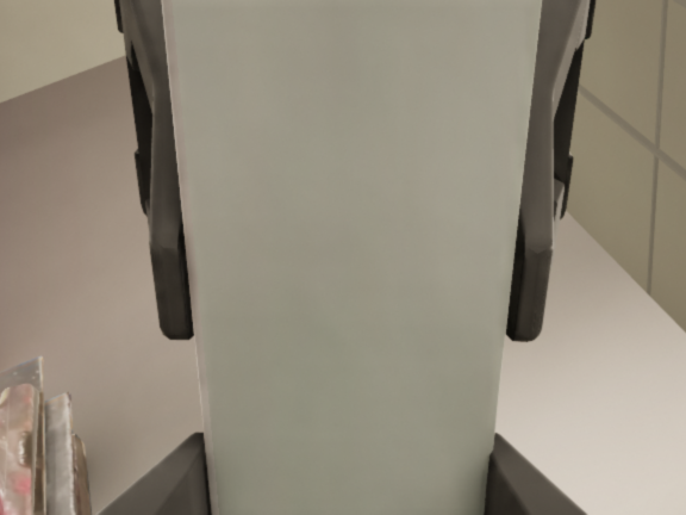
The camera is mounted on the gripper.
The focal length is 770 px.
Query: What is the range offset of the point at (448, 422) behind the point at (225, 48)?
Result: Around 2.0 cm deeper.
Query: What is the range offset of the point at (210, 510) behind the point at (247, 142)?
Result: Around 2.7 cm deeper.
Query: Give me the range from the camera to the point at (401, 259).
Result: The depth is 9.0 cm.
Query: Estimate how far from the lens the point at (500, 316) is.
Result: Maybe 9.3 cm.
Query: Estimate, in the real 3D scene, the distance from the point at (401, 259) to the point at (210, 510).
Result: Somewhere around 4.9 cm.
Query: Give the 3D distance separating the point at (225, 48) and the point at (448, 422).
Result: Straight line: 5.4 cm.
